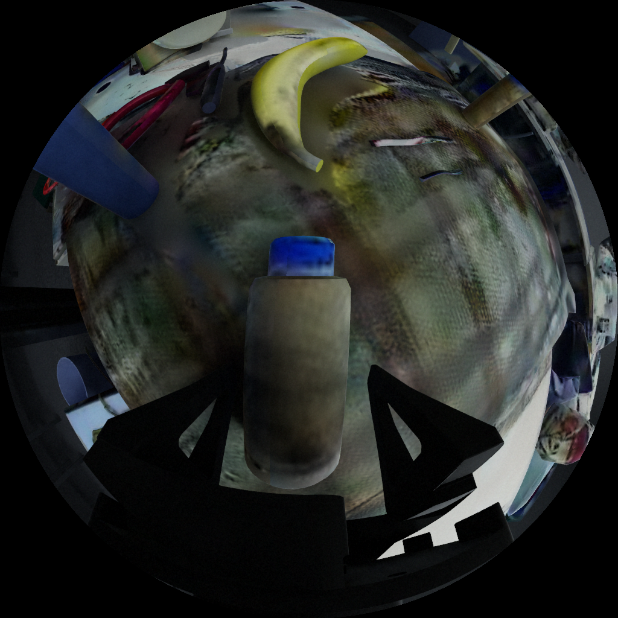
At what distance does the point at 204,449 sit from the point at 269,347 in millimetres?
61

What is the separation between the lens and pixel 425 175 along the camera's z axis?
140 millimetres

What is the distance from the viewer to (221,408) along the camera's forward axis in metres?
0.093

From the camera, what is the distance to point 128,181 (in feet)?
0.237

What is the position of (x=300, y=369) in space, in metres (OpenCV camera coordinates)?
(-0.003, 0.024, 0.084)

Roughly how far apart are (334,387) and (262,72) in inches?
8.20

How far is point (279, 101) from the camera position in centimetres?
9.0

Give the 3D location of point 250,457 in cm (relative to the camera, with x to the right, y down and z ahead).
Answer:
(-3.1, 7.9, 9.2)

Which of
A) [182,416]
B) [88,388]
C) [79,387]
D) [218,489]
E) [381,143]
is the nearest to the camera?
[218,489]

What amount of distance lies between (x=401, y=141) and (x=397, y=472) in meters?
0.236

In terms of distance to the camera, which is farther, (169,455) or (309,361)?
(309,361)

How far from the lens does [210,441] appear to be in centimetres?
8.1

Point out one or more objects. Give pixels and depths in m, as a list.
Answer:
- pliers [131,143]: 0.080 m
- dark screwdriver [209,95]: 0.090 m
- yellow banana [288,69]: 0.080 m
- beige thread cone [302,407]: 0.084 m

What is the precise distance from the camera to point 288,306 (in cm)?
8.5

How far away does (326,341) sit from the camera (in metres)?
0.087

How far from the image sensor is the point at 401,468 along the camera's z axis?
0.241 feet

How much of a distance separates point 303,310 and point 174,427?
0.212 ft

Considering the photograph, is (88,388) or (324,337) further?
(88,388)
